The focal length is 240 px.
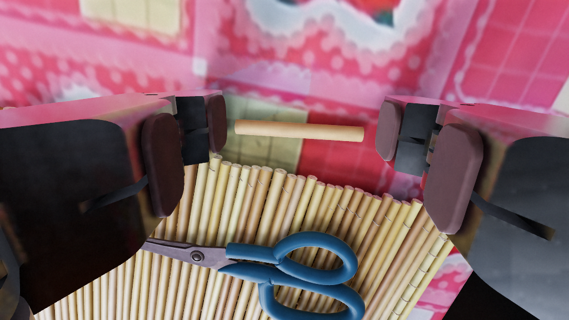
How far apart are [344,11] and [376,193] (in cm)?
12.0

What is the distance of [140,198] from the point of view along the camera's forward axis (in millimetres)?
60

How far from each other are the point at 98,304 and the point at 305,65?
10.55 inches

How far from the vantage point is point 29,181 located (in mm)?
42

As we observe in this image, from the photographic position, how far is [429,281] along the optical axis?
180 mm

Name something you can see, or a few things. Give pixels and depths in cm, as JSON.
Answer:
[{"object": "blue handled scissors", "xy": [281, 273], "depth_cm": 17.4}, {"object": "loose bamboo stick", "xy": [266, 125], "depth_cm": 15.3}]

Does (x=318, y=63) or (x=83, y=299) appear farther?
(x=83, y=299)

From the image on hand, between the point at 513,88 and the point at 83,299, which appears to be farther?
the point at 83,299

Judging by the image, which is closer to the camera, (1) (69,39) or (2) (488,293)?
(1) (69,39)

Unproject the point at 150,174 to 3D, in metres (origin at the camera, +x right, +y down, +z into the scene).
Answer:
(-0.035, 0.004, 0.063)

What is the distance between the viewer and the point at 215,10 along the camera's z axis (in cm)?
14.1

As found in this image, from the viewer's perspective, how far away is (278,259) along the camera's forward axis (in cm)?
16.7

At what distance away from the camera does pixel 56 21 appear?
0.488 feet

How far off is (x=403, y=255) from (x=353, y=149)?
8.6 centimetres

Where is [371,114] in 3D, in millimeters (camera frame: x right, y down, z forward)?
(56, -29, 155)

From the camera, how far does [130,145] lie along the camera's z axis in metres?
0.06

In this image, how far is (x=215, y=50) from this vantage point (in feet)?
0.49

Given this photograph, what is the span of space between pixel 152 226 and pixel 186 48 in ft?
0.40
